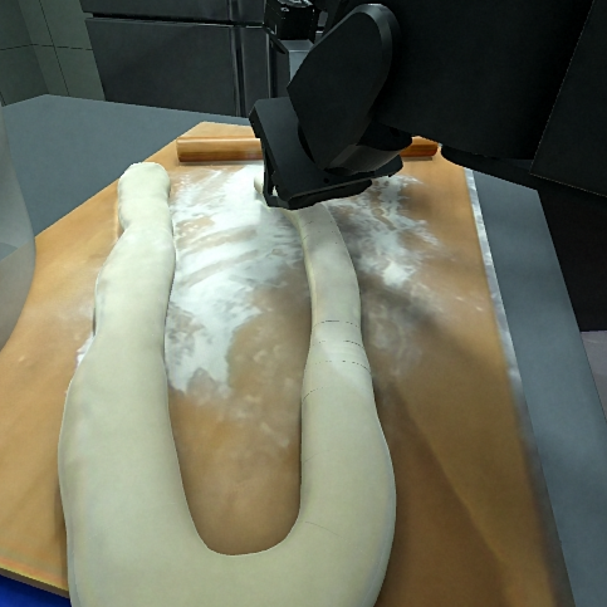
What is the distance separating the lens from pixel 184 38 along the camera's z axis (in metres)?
1.11

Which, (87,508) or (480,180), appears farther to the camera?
(480,180)

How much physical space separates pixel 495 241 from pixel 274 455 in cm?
27.8

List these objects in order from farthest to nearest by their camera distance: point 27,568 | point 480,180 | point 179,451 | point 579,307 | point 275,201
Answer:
point 579,307 > point 480,180 > point 275,201 > point 179,451 > point 27,568

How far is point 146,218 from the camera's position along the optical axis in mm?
284

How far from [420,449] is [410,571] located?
0.162 feet

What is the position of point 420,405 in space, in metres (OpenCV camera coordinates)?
(0.058, 0.050, 0.203)

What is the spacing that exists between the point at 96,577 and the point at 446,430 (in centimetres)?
14.9

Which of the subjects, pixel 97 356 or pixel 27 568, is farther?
pixel 97 356

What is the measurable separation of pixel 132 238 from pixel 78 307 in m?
0.06

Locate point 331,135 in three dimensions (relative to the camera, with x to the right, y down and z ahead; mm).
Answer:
(15, -92, 217)

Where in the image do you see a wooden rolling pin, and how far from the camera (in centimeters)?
(213, 151), 41.4 centimeters

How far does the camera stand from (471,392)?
0.689 ft

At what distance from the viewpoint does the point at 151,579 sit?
12.0 centimetres

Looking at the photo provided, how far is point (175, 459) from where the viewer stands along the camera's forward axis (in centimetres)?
16.1

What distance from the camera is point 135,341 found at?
195 millimetres

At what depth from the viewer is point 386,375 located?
0.710 ft

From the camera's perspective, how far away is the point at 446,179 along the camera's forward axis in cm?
41.4
